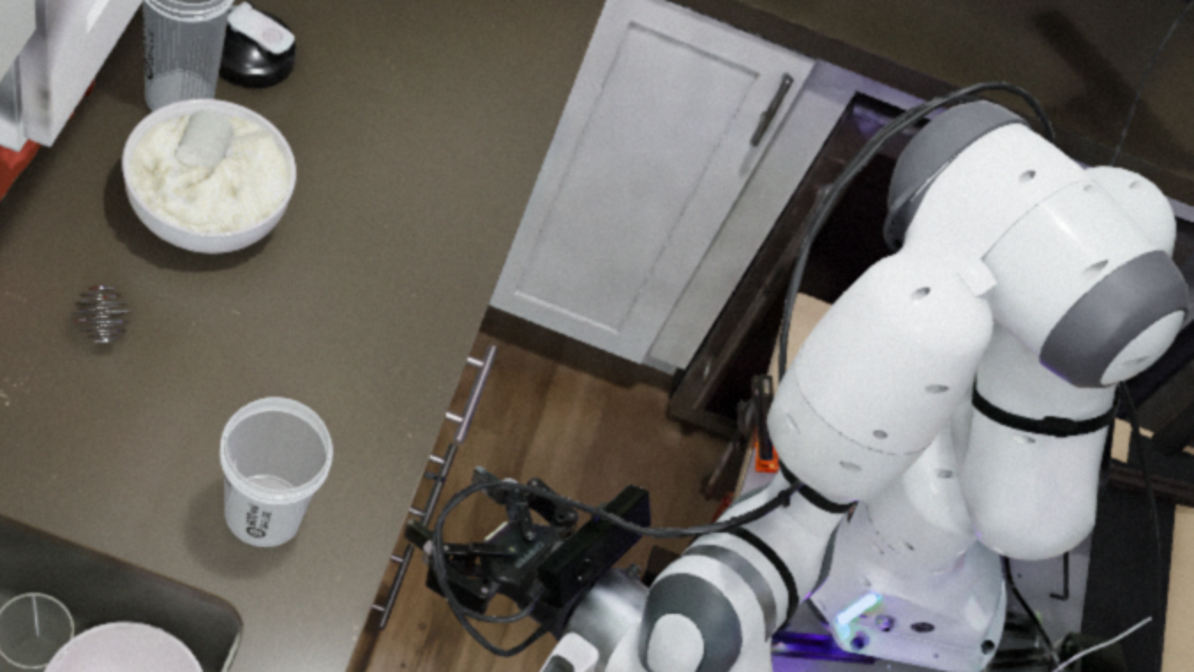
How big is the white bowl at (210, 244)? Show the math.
Real size ≈ 16.5 cm
Opposite edges: (125, 148), (289, 202)
Apparent size = √((289 - 125)² + (202 - 148)²) = 173 px
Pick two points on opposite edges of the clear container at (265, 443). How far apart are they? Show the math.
Real size ≈ 8.6 cm
Opposite edges: (223, 471), (328, 471)
Apparent size = 328 - 223 = 105 px
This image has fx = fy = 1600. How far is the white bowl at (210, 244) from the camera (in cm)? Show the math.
Distance = focal length · real size / apparent size = 1600 · 16.5 / 173 = 152.6 cm
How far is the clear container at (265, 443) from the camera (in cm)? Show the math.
Distance = focal length · real size / apparent size = 1600 · 8.6 / 105 = 131.0 cm
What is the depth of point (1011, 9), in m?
2.03
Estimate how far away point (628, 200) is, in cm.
229.1
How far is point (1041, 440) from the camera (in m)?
1.25
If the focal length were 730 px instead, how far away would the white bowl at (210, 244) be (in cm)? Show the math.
Distance = focal length · real size / apparent size = 730 · 16.5 / 173 = 69.6 cm
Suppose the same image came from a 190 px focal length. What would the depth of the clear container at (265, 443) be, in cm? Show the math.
Distance = focal length · real size / apparent size = 190 · 8.6 / 105 = 15.6 cm
